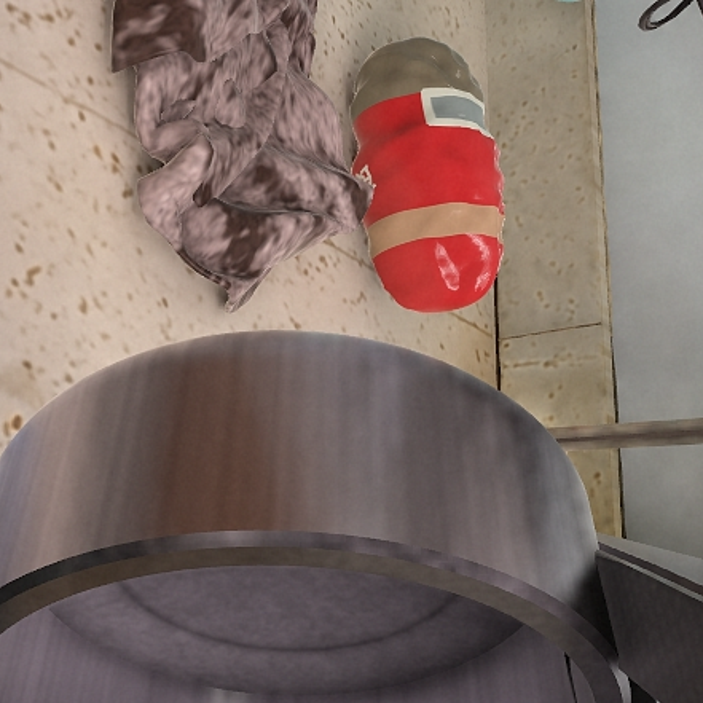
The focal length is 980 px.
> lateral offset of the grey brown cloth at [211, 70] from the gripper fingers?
4.9 centimeters left, more or less.
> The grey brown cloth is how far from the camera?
Approximately 44.2 centimeters.
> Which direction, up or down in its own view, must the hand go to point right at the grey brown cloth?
Up, in the camera frame.
